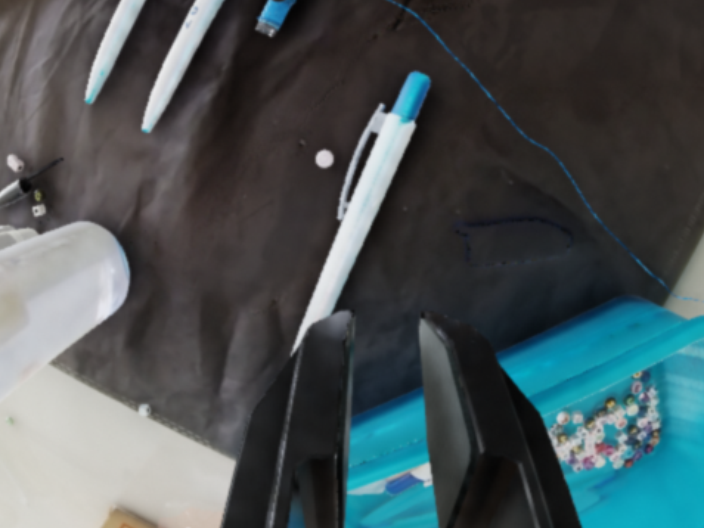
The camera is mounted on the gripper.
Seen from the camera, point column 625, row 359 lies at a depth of 10.8 cm.
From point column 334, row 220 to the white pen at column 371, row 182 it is 2.6 cm.
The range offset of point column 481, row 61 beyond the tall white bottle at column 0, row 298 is 4.6 cm.
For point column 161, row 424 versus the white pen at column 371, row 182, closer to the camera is the white pen at column 371, row 182.
